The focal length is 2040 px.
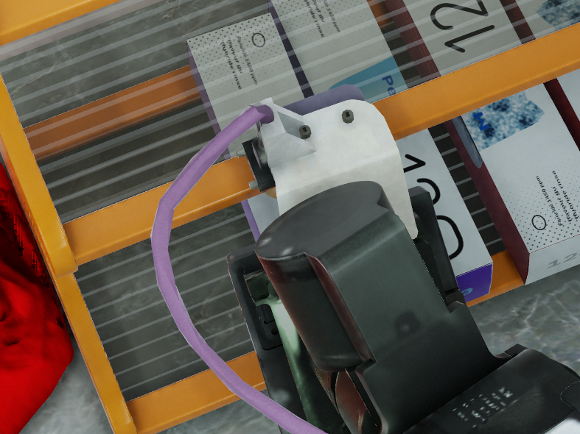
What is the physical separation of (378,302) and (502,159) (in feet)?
0.869

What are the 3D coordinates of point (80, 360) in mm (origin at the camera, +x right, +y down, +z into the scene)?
(-109, 75, 1057)

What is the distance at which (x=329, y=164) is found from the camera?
0.875 m

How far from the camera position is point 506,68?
0.938m

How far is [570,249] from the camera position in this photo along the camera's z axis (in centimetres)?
101.3

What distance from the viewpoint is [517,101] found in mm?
1037

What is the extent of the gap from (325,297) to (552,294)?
299 millimetres

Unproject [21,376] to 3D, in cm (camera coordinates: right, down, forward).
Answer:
(-13.5, 8.0, 101.5)

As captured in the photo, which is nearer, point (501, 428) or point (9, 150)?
point (501, 428)

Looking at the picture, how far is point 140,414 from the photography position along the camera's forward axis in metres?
1.014

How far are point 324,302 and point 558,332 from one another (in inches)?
11.49

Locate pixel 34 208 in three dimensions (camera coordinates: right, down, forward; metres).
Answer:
(-0.113, -0.004, 0.899)

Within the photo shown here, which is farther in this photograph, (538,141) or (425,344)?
(538,141)

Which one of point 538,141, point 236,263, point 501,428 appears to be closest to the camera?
point 501,428

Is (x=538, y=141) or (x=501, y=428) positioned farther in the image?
(x=538, y=141)

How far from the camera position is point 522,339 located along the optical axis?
1053mm

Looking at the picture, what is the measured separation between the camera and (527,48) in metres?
0.942

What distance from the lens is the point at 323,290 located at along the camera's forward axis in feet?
2.588

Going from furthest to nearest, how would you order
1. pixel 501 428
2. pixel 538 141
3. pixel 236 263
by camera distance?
pixel 538 141
pixel 236 263
pixel 501 428

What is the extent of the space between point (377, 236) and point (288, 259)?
0.038 metres

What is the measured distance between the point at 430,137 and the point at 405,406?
0.883ft

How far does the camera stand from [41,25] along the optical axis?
0.807 m

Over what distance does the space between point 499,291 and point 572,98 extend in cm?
10.5
